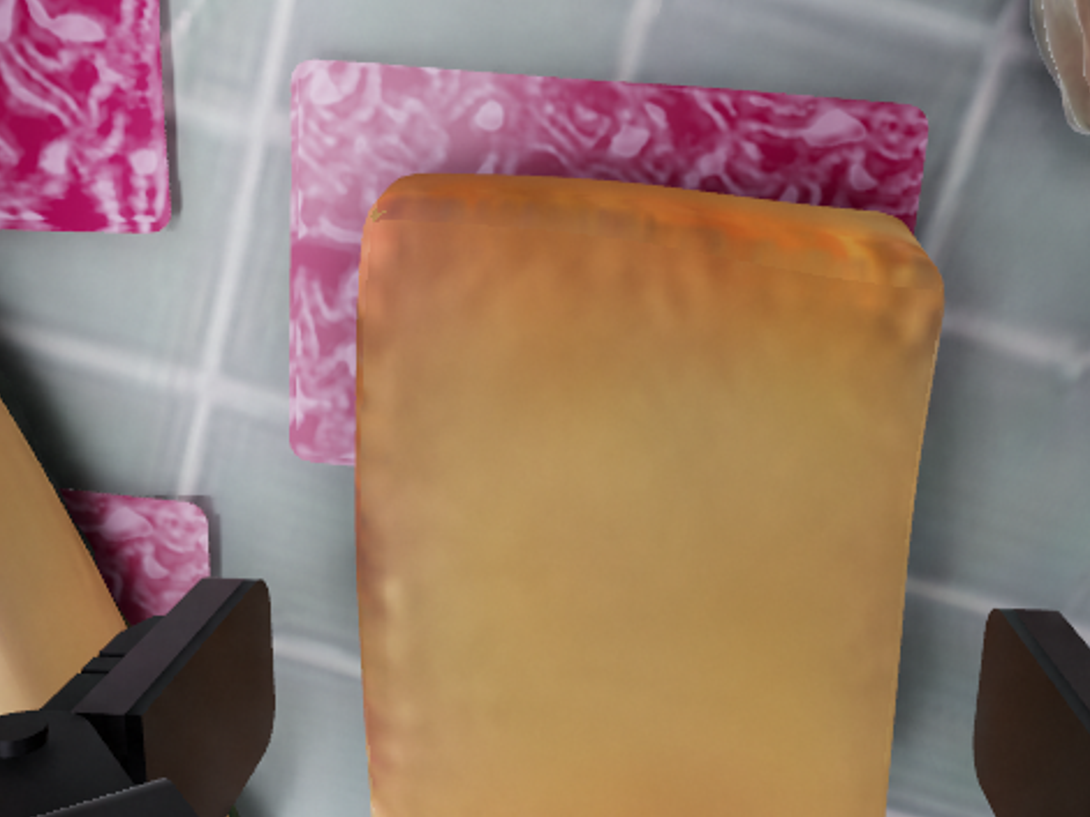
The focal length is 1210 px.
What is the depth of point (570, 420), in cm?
14.8
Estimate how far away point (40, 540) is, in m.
0.166
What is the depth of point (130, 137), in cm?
16.8
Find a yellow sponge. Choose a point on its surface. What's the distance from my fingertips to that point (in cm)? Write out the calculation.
Where the fingertips would meet: pixel (621, 648), depth ≈ 15.0 cm
Yellow sponge: pixel (676, 394), depth ≈ 14.7 cm
Ahead = object depth - fingertip depth = 14.7 - 15.0 = -0.3 cm
Right of the fingertips ≈ 0.7 cm
Down from the fingertips ≈ -3.1 cm
Total distance = sqrt(ahead^2 + right^2 + down^2) = sqrt((-0.3)^2 + 0.7^2 + (-3.1)^2) = 3.2 cm
